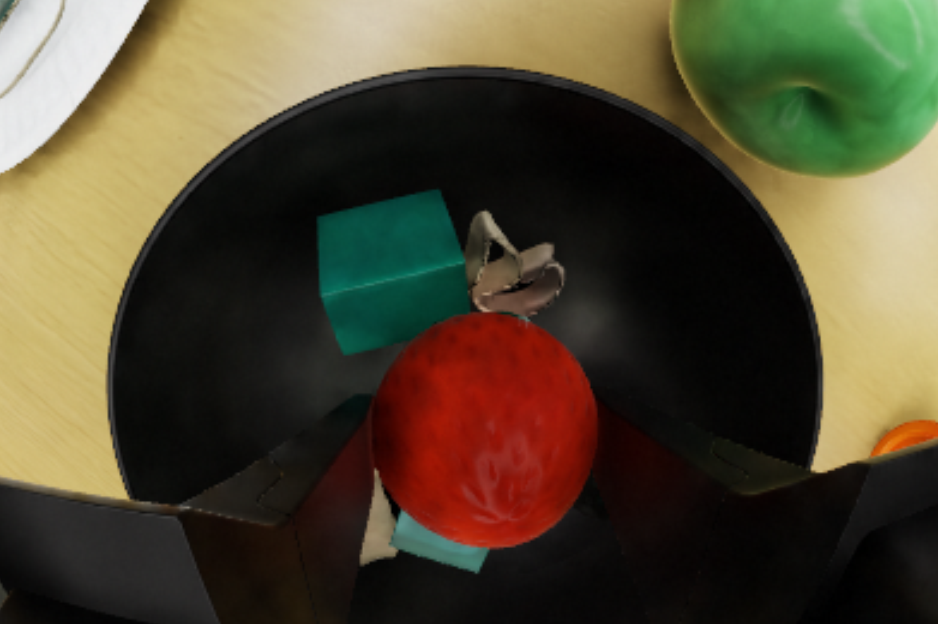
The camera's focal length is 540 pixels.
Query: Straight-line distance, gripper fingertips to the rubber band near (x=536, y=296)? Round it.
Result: Around 5cm.
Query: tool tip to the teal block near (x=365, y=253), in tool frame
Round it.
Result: Left: 2cm; up: 3cm; forward: 3cm.
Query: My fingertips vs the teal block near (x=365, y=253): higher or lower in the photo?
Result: Lower.
